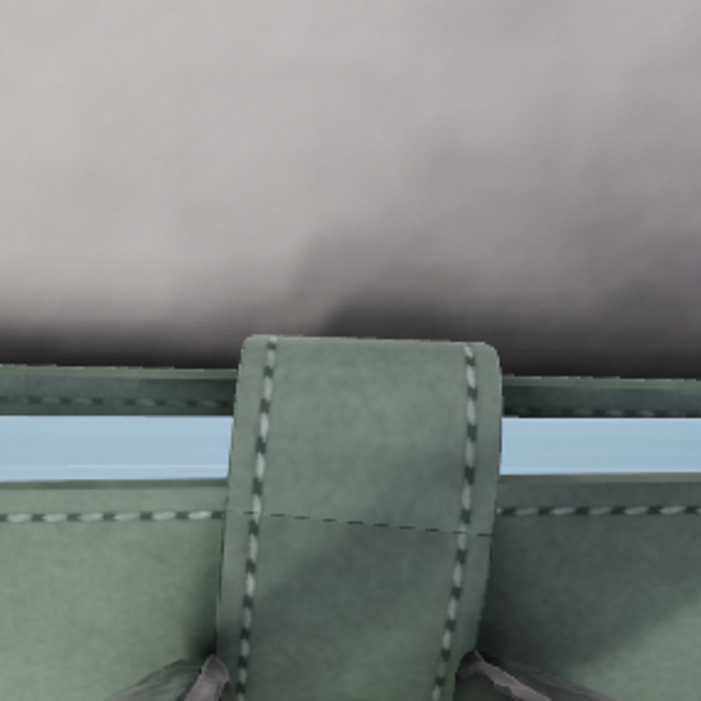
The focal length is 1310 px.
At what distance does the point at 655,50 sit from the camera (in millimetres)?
117

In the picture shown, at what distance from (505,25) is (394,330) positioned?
3.2cm

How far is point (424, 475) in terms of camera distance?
10.5cm

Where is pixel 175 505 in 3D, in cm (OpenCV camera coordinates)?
(-1.4, 1.3, 10.5)

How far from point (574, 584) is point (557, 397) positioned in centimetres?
2.0

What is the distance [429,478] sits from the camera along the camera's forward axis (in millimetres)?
105

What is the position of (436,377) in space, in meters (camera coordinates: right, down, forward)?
(0.007, 0.002, 0.109)

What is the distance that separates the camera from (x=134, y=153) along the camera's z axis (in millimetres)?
121

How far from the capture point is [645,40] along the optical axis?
11.7 centimetres

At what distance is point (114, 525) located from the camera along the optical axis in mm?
106

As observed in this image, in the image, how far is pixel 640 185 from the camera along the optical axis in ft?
0.405

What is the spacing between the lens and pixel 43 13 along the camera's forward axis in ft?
0.375

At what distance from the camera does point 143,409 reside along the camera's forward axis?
0.122 m

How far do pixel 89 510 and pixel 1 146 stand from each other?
0.037m

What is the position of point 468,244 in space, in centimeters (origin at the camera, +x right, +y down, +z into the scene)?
(1.1, -1.0, 12.6)
